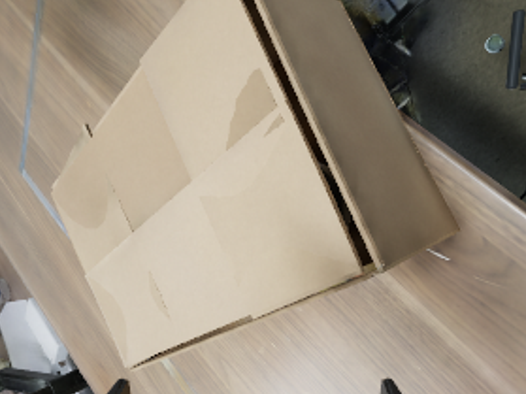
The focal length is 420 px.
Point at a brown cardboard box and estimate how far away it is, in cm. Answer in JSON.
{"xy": [166, 200], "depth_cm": 32.6}
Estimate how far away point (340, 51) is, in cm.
30.3
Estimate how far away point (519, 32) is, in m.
0.69
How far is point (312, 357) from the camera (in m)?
0.45
